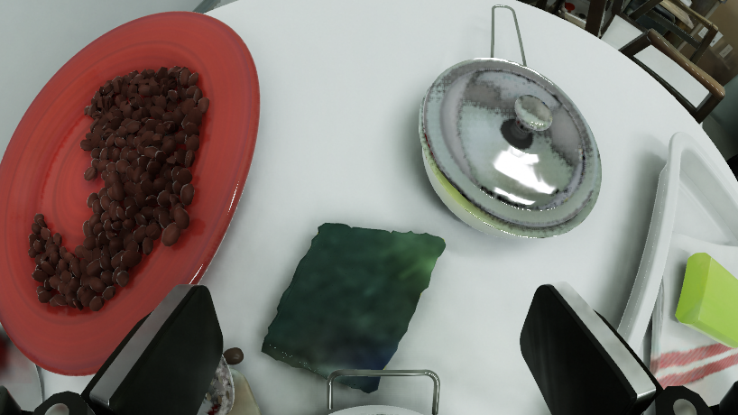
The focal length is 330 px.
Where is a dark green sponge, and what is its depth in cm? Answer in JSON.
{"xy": [365, 272], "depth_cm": 13.5}
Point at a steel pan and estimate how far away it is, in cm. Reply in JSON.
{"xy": [486, 226], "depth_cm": 14.2}
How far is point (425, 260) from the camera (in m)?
0.14
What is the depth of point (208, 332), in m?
0.07
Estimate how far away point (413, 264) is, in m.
0.14
